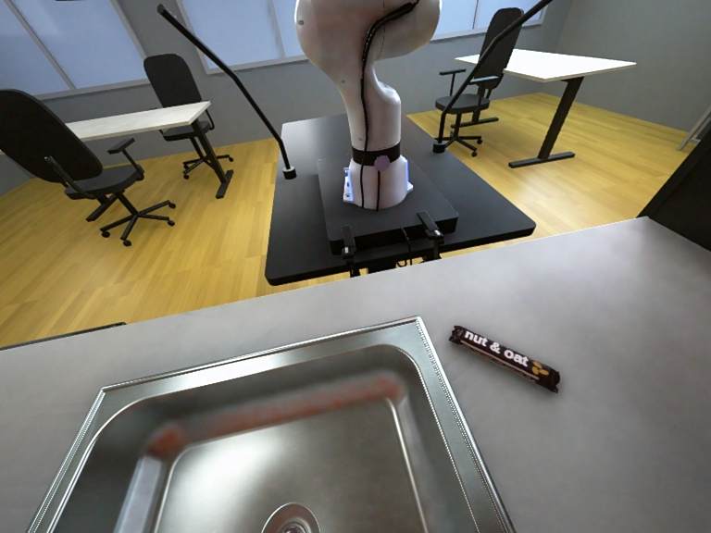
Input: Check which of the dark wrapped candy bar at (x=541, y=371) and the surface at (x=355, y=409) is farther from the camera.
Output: the surface at (x=355, y=409)
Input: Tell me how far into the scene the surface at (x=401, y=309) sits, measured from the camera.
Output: 407 millimeters
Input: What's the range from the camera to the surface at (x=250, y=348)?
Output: 385 millimeters
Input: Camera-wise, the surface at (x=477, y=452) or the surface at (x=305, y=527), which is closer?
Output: the surface at (x=477, y=452)
